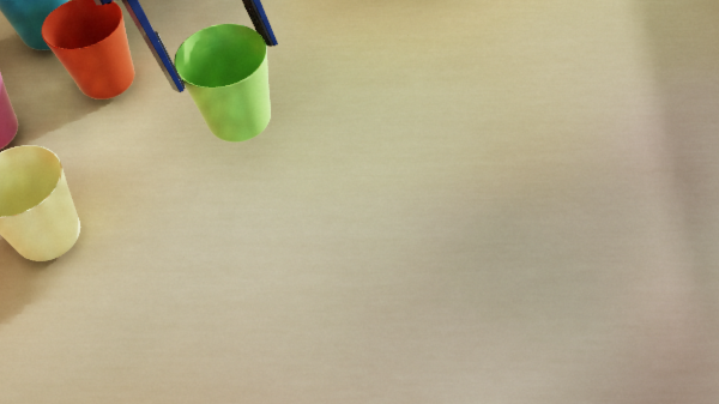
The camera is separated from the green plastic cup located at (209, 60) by 820 mm.
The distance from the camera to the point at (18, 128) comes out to 962 mm.
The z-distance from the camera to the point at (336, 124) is 921 mm.
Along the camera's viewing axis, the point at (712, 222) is 803 mm out.
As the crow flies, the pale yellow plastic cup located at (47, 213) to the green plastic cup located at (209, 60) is 185 mm.
